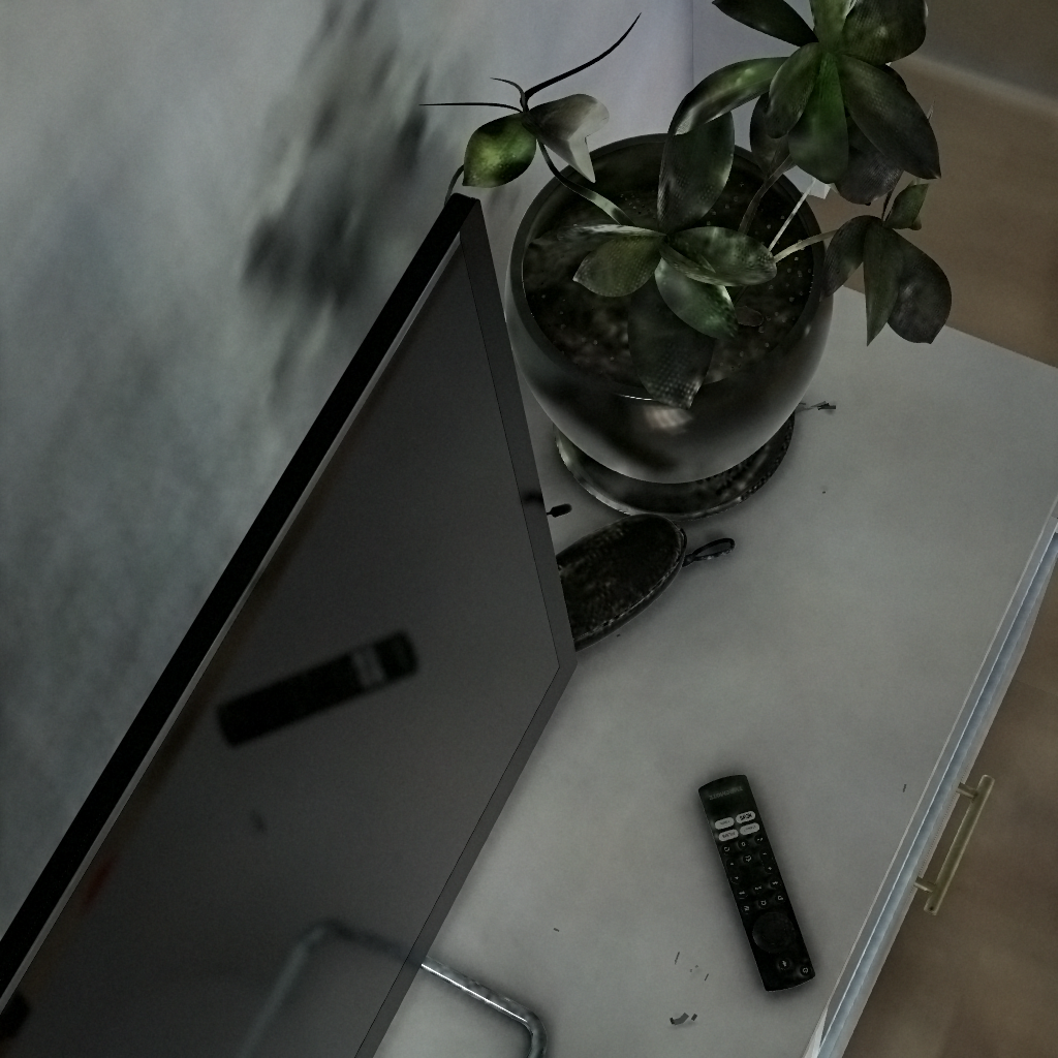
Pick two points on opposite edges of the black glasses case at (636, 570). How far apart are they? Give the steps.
Physical size ≈ 6.8 cm
Endpoints: (605, 524), (657, 599)
Size in pixels = √((657 - 605)² + (599 - 524)²) = 91 px
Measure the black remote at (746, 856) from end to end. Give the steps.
Physical size ≈ 15.7 cm
Endpoints: (720, 778), (792, 987)
Size in pixels = √((792 - 720)² + (987 - 778)²) = 221 px
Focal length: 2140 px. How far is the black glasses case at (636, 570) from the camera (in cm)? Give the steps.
Distance = focal length · physical size / size in pixels = 2140 · 6.8 / 91 = 159.9 cm
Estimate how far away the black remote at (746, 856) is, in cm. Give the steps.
Distance = focal length · physical size / size in pixels = 2140 · 15.7 / 221 = 152.0 cm
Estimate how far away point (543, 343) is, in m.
1.45
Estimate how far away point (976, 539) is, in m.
1.62
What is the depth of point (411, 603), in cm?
117.9
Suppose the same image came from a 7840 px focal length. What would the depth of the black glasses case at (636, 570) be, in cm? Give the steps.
Distance = focal length · physical size / size in pixels = 7840 · 6.8 / 91 = 585.8 cm
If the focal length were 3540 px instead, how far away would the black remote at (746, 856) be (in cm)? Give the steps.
Distance = focal length · physical size / size in pixels = 3540 · 15.7 / 221 = 251.5 cm
